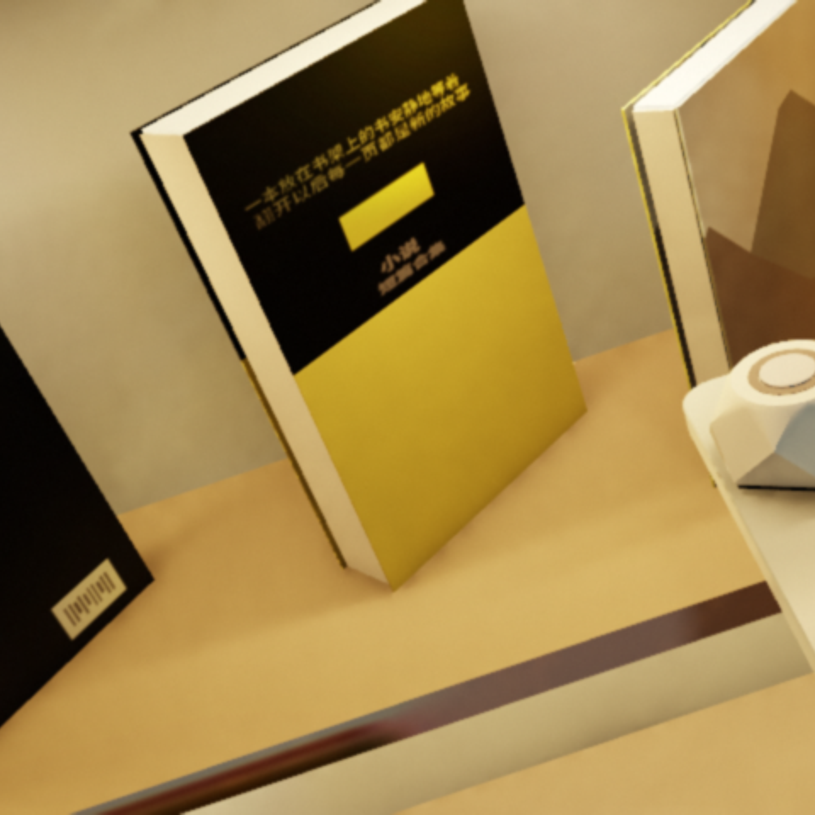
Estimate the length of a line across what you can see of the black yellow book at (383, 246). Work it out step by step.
Physical size: about 26.2 cm
Opposite edges: (286, 48), (502, 490)
Size in pixels = sqrt((502 - 286)^2 + (490 - 48)^2) = 492 px
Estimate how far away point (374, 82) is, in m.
0.533
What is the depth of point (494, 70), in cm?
64.5
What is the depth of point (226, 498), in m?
0.728
